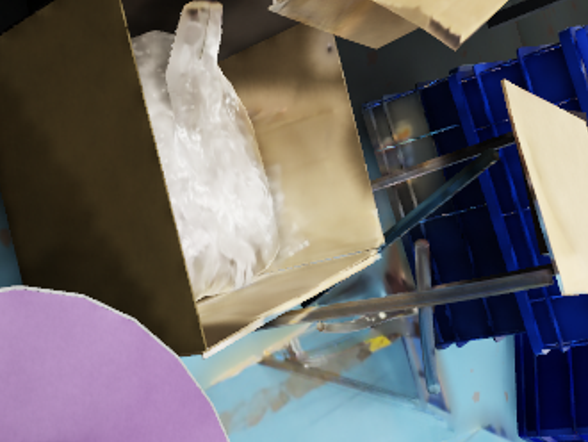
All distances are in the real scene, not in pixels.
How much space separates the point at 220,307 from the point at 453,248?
2.740 feet

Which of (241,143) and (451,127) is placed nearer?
(241,143)

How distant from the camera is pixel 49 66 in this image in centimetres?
105.0

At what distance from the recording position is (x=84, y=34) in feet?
3.302

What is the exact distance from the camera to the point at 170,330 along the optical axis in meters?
0.978

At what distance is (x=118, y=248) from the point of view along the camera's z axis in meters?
1.013

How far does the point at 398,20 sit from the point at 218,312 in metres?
0.464

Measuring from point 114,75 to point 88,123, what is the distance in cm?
7.5

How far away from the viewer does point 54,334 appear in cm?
77.8

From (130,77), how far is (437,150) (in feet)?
3.451

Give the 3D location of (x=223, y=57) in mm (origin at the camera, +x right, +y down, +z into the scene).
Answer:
(-128, -294, 1523)

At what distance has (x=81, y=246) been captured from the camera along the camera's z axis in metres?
1.052

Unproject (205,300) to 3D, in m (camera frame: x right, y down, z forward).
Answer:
(-0.143, 0.128, 1.359)

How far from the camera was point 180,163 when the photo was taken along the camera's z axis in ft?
3.900

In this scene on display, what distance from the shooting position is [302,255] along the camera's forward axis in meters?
1.413

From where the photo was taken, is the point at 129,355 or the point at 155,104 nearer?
the point at 129,355

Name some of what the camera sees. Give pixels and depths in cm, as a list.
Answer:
- cardboard sheet (556,134): 133.9 cm
